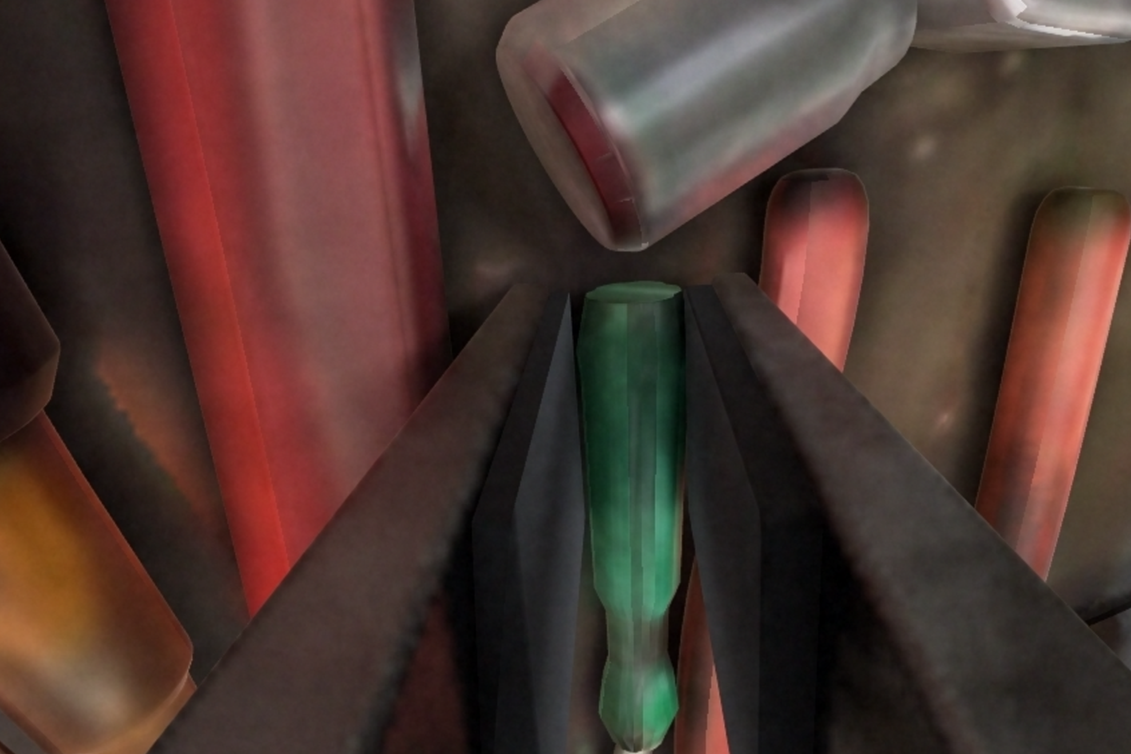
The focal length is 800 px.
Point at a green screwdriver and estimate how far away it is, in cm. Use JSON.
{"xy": [641, 711], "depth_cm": 10.5}
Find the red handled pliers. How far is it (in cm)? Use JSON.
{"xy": [1084, 302], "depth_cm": 10.1}
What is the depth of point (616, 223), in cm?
7.0
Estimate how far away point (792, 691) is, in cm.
4.3
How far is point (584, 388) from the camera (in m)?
0.090
